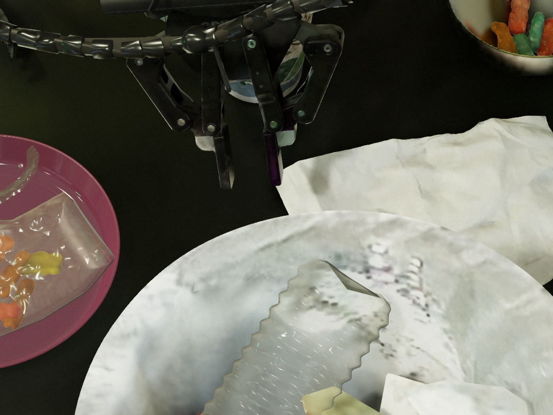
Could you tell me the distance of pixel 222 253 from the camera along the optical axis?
1.241 m

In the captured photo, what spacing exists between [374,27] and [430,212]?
0.174 meters

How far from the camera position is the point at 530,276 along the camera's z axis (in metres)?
1.227

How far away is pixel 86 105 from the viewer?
164.3 cm

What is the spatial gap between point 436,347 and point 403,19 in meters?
0.457

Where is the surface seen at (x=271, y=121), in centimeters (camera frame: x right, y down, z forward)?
(-0.3, -5.4, 146.8)

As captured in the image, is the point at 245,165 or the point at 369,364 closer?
the point at 369,364

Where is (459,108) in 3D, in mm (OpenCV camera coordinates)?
(127, -69, 1638)

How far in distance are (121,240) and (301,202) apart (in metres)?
0.124

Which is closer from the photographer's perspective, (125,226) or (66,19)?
(125,226)

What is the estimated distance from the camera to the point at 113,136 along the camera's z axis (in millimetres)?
1628

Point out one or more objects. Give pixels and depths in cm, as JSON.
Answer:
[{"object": "clear plastic packet", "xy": [1, 261], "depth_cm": 154.1}, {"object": "yellow-orange gummy sweet", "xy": [507, 40], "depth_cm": 165.7}, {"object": "orange gummy sweet", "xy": [544, 47], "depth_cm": 165.4}, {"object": "clear plastic packaging", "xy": [318, 345], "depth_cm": 123.1}]

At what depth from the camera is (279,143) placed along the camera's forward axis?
58.30 inches

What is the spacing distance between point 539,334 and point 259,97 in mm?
315

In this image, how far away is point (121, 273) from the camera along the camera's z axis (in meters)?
1.564

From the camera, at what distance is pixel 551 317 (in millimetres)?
1215

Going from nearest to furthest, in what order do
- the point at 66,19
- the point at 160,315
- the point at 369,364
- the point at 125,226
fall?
the point at 160,315
the point at 369,364
the point at 125,226
the point at 66,19

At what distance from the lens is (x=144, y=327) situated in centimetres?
121.8
